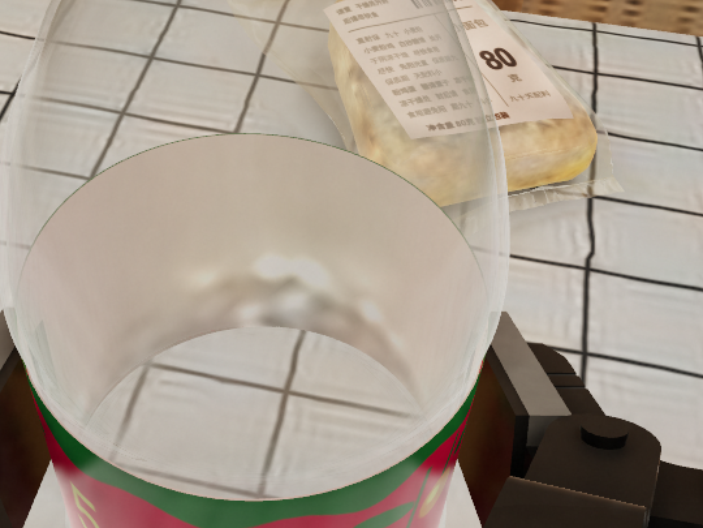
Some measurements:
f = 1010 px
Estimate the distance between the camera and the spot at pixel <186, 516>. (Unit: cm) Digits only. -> 11.5
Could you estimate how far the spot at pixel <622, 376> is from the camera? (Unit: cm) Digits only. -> 34.4
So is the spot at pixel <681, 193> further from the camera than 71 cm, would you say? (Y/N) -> N
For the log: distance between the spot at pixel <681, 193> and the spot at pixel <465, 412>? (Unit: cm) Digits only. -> 30.2
